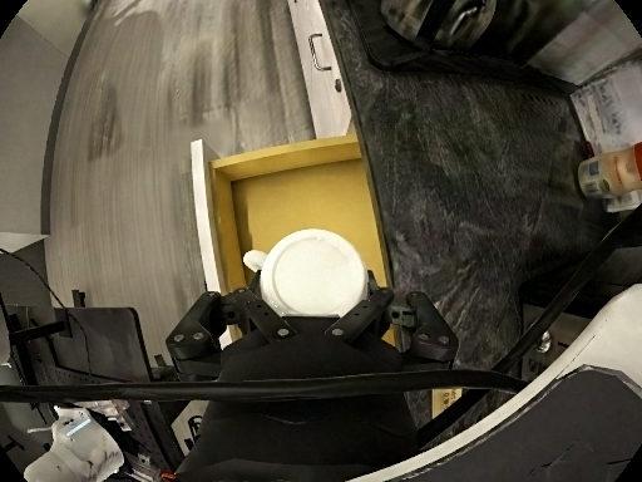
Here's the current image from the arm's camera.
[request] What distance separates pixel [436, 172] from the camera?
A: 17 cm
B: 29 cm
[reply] B
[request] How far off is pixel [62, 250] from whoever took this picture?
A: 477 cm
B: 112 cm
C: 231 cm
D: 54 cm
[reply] B
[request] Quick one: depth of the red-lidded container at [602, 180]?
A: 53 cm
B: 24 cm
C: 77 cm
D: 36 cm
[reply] B
